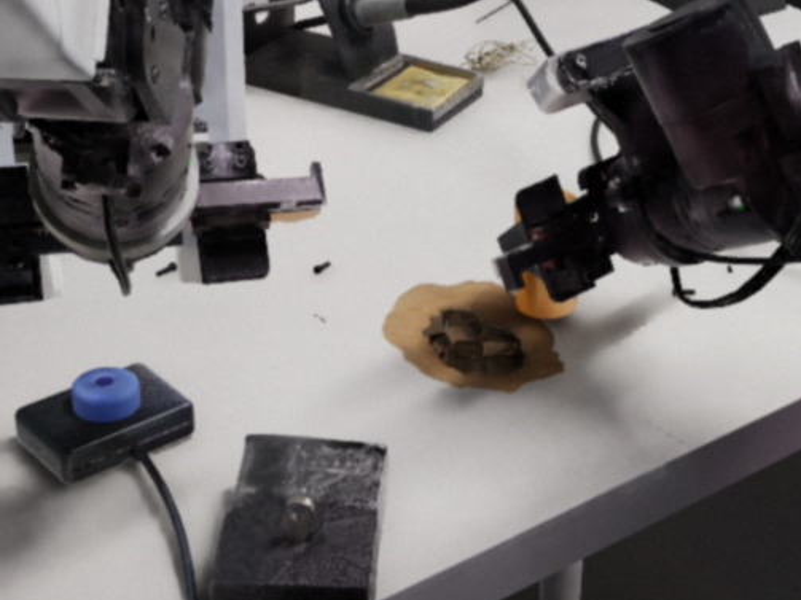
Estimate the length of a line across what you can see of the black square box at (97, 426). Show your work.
Actual span ≈ 7.5 cm
Endpoints: (32, 452), (182, 394)
Span in the image = √((182 - 32)² + (452 - 394)²) = 161 px
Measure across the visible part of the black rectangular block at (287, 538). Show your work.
Actual span ≈ 6.8 cm
Endpoints: (220, 532), (378, 546)
Span in the image = √((378 - 220)² + (546 - 532)²) = 159 px
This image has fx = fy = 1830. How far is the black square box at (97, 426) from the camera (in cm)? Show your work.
Depth = focal length × actual span / span in the image = 1830 × 7.5 / 161 = 85.2 cm
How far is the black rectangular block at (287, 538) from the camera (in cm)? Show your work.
Depth = focal length × actual span / span in the image = 1830 × 6.8 / 159 = 78.3 cm
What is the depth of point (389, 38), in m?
1.249
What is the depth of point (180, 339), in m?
0.965
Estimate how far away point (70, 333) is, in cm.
96.7
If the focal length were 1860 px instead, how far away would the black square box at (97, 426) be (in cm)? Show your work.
Depth = focal length × actual span / span in the image = 1860 × 7.5 / 161 = 86.6 cm
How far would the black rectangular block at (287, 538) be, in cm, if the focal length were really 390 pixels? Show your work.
Depth = focal length × actual span / span in the image = 390 × 6.8 / 159 = 16.7 cm
